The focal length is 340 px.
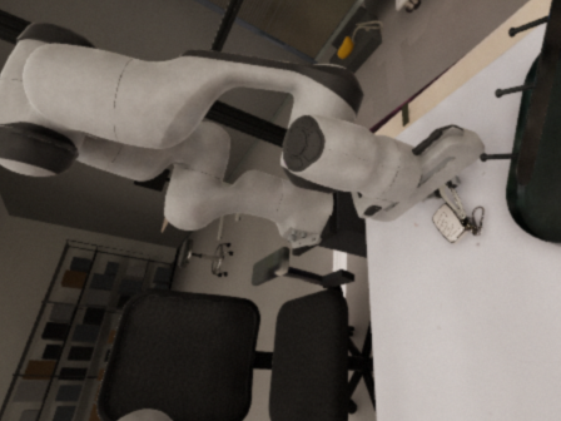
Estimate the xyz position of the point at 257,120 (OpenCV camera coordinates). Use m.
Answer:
(-0.118, -0.500, 1.905)

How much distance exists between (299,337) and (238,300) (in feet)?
1.036

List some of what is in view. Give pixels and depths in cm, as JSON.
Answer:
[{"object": "white key fob", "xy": [446, 221], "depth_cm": 52.2}, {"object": "office chair", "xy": [200, 333], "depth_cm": 139.4}]

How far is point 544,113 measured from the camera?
26.7 cm

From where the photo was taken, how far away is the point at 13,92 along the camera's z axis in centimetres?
47.7

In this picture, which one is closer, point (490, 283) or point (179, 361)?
point (490, 283)

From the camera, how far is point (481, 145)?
427 millimetres

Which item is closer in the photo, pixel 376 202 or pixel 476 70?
pixel 376 202

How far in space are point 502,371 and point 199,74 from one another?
542mm

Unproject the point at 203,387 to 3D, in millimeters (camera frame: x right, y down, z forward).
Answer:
(-281, 667, 1318)

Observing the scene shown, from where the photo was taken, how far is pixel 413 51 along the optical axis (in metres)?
1.796

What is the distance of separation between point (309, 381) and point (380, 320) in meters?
0.626

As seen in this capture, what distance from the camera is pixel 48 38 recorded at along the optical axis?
496mm

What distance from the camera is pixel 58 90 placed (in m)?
0.418

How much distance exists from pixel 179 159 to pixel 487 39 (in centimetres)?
64.7

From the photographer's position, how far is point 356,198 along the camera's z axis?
1.709ft

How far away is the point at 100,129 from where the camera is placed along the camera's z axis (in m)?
0.445

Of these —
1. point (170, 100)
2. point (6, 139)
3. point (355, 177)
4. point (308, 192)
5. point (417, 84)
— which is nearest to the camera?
point (355, 177)
